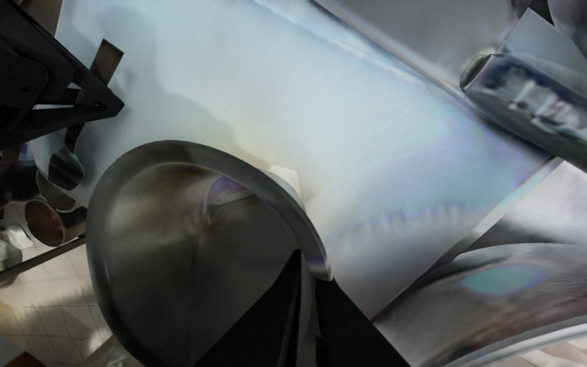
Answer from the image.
Q1. To center the dark utensil at (63, 177) on the gripper's axis, what sideways and vertical motion is required (inches)?
A1. Left by 8.7 inches, then up by 0.2 inches.

Q2. How far must the jaws travel forward to reach the level of the dark utensil at (63, 177) (inches)?
A2. 3.1 inches.

